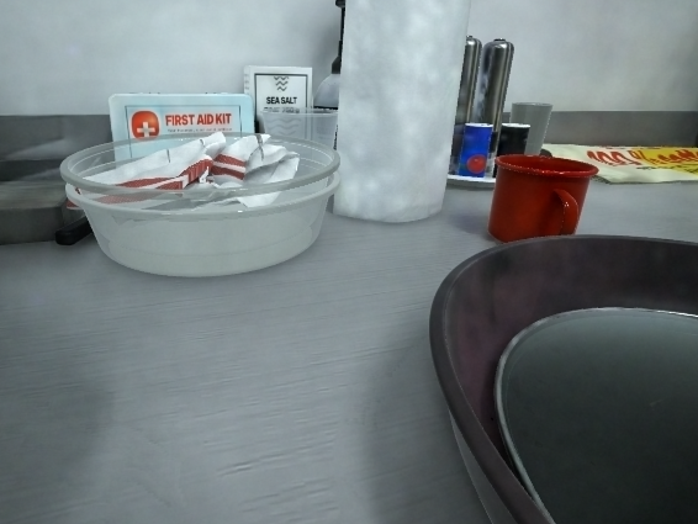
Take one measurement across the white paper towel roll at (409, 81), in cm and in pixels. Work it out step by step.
Physical span ~ 13.4 cm
Edges: (340, 77), (459, 85)
Span in the image = sqrt((459 - 340)**2 + (85 - 77)**2) = 119 px
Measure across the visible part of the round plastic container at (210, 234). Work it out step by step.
Physical span ~ 19.6 cm
Edges: (92, 231), (321, 222)
Span in the image = sqrt((321 - 92)**2 + (231 - 222)**2) = 229 px
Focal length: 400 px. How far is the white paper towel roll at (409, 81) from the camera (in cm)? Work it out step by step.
Distance = focal length * physical span / span in the image = 400 * 13.4 / 119 = 45.0 cm
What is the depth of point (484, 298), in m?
0.24
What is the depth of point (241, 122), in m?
0.60
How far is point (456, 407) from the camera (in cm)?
12.9
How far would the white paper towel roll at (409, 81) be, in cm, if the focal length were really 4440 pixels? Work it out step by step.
Distance = focal length * physical span / span in the image = 4440 * 13.4 / 119 = 500.0 cm
